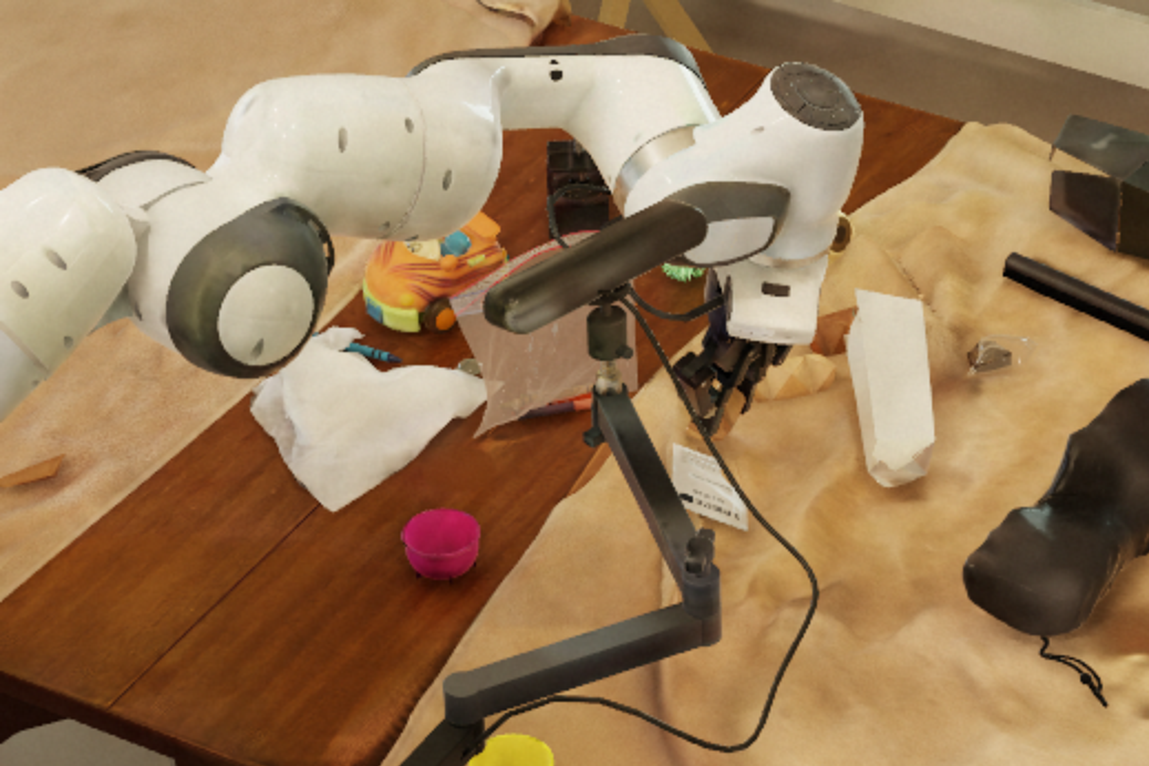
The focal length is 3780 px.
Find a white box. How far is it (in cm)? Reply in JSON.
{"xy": [891, 324], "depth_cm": 298.7}
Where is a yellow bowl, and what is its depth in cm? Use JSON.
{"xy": [519, 762], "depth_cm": 267.4}
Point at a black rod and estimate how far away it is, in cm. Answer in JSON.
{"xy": [1085, 297], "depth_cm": 310.5}
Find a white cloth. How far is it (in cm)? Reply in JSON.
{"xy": [330, 404], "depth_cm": 300.3}
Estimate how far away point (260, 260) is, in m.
2.391
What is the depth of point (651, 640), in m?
2.352
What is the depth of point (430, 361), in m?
3.094
